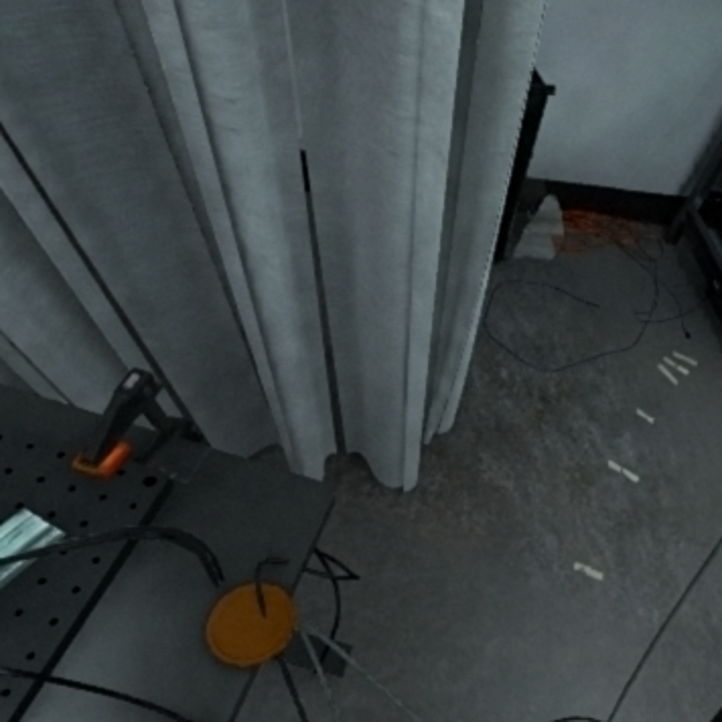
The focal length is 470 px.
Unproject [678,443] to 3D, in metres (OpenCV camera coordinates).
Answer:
(1.159, 0.294, 1.425)

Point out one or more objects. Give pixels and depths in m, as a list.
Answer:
- round orange lid (256, 643): 0.399 m

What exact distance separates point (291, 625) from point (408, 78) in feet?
1.867

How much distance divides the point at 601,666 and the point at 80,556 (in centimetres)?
121.1

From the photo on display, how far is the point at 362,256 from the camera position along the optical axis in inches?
33.78

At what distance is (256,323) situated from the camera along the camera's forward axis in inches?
35.50

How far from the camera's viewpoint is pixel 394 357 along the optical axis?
0.927 meters

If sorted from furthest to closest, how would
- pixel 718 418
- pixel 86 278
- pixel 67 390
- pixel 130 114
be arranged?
pixel 718 418
pixel 67 390
pixel 86 278
pixel 130 114

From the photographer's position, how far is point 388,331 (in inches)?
34.86

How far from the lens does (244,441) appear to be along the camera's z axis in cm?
138.1

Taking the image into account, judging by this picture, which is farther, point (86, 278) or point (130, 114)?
point (86, 278)

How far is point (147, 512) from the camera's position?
476 millimetres

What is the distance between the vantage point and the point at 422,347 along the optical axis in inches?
35.63

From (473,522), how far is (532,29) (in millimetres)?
1093

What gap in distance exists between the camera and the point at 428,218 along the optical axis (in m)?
0.712

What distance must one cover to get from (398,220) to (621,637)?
1.203 m

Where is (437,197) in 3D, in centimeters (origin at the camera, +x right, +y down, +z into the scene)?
(12.4, -20.1, 69.8)
